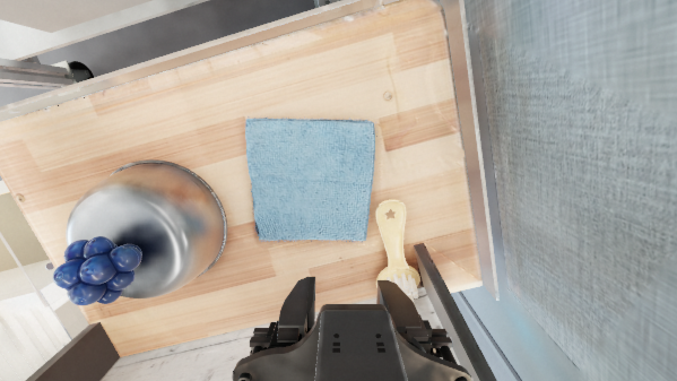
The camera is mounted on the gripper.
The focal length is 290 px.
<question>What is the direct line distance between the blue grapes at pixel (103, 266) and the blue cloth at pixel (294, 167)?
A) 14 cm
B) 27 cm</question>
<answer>A) 14 cm</answer>
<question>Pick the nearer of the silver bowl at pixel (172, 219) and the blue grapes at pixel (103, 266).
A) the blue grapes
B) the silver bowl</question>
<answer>A) the blue grapes</answer>
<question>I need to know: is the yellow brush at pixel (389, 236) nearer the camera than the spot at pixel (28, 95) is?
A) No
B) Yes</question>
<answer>B) Yes</answer>
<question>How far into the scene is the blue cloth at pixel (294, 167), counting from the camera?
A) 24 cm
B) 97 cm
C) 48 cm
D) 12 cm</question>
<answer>A) 24 cm</answer>
